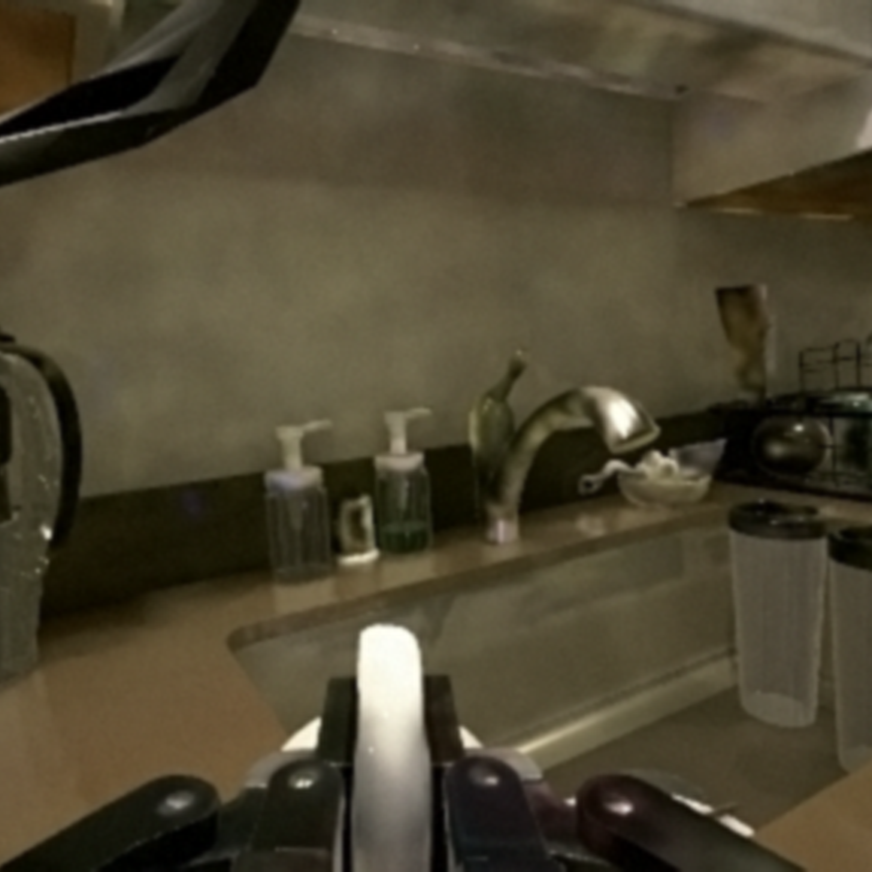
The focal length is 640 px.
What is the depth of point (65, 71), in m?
0.48
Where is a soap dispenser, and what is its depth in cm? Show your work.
Location: (301, 501)
Edge pixels: (298, 424), (298, 581)
Span in the image = 581 - 424 = 157 px
True span ≈ 16.2 cm
Distance = focal length × true span / span in the image = 640 × 16.2 / 157 = 66.0 cm
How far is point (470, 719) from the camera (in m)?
0.69
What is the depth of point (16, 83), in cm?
49.2
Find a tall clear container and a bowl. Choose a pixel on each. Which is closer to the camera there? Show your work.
Tall clear container: at (767, 637), depth ≈ 71.7 cm
Bowl: at (661, 488), depth ≈ 84.0 cm
Depths: 71.7 < 84.0
Answer: tall clear container
